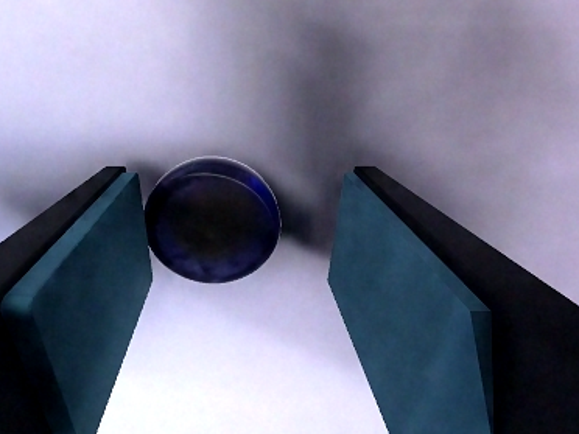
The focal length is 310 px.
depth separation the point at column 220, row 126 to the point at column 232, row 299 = 0.9 inches
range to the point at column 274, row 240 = 2.8 inches
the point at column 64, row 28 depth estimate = 2.0 inches
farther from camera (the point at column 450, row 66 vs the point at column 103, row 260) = the point at column 450, row 66
